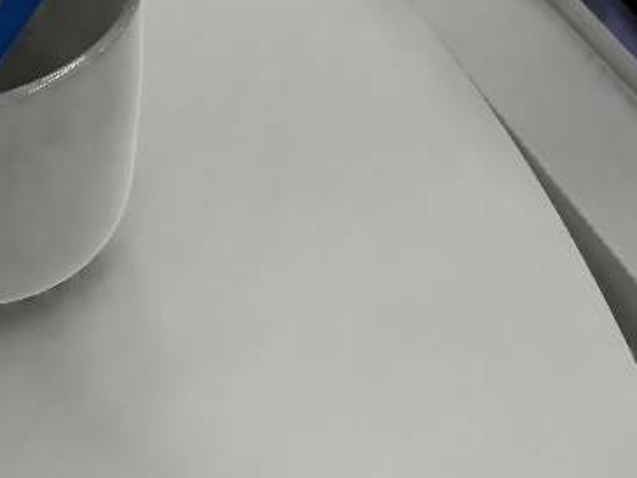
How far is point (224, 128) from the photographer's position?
0.284 m

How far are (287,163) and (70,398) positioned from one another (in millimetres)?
117

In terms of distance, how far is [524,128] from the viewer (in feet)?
1.071

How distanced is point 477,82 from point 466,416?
0.539 ft

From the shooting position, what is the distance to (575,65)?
360 mm

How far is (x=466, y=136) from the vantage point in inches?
12.18

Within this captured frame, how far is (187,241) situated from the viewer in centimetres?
25.1

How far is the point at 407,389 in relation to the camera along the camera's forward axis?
23.5cm

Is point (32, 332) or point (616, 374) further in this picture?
point (616, 374)

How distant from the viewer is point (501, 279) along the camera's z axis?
0.269 metres

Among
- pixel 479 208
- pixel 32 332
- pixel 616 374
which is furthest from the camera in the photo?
pixel 479 208

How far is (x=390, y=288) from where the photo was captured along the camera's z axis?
257mm

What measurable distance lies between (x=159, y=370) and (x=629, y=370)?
158mm

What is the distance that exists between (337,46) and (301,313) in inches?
5.37

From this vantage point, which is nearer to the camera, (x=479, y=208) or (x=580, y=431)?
(x=580, y=431)

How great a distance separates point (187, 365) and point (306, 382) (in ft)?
0.119

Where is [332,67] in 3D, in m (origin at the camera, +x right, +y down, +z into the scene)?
(0.006, -0.072, 0.318)

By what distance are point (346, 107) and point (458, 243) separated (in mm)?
74

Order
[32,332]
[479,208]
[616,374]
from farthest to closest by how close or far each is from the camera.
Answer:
[479,208] > [616,374] > [32,332]

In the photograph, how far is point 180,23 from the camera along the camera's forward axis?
1.030ft

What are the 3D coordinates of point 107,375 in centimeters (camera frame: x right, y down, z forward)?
(-6.1, 4.0, 21.8)

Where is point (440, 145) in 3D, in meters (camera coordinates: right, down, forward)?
(0.049, -0.038, 0.303)
